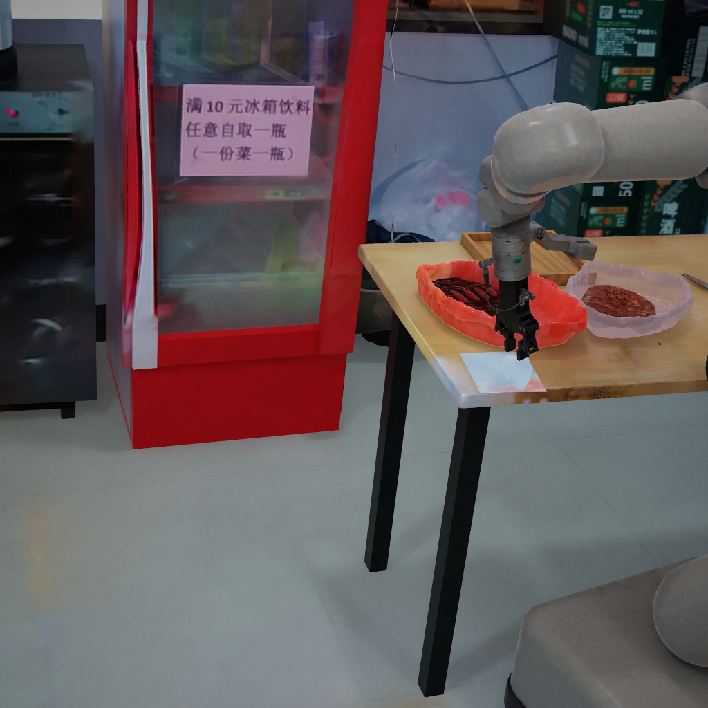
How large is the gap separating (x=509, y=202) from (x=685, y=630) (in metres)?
0.833

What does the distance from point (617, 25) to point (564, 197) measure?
1.742 ft

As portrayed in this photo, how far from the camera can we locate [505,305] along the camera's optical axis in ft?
6.076

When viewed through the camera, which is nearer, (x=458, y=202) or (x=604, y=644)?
(x=604, y=644)

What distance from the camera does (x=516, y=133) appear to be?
4.502 feet

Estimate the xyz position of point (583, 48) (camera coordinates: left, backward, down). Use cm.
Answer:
(-61.5, -320.9, -81.9)

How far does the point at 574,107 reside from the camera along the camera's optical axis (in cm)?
137.2

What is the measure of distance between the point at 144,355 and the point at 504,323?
4.020 feet

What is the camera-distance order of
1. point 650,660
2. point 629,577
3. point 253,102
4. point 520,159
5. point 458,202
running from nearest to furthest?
point 520,159 < point 650,660 < point 629,577 < point 253,102 < point 458,202

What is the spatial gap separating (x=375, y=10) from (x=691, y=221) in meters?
1.342

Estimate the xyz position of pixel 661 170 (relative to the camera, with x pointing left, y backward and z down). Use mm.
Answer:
(-380, -1480, -227)

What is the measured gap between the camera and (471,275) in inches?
86.92

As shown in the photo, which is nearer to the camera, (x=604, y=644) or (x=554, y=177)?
(x=554, y=177)

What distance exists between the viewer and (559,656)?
2.068m

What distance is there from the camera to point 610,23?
10.316ft

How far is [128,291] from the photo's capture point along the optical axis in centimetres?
277.8

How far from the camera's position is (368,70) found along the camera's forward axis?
104.60 inches
